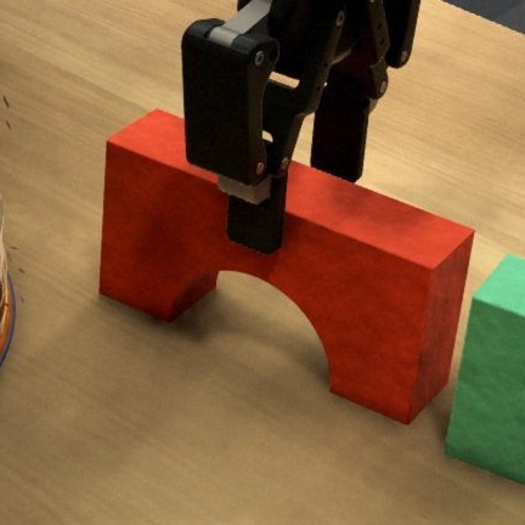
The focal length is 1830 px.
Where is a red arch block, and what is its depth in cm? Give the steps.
Pixel: (162, 233)
Edges: (103, 198), (456, 333)
Apparent size = sqrt((456 - 103)^2 + (333 - 198)^2) = 378 px
Actual size ≈ 15.4 cm
Distance = focal length * actual size / apparent size = 1830 * 15.4 / 378 = 74.6 cm
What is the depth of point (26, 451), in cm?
67.6
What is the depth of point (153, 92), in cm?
92.7
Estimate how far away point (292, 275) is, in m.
0.713
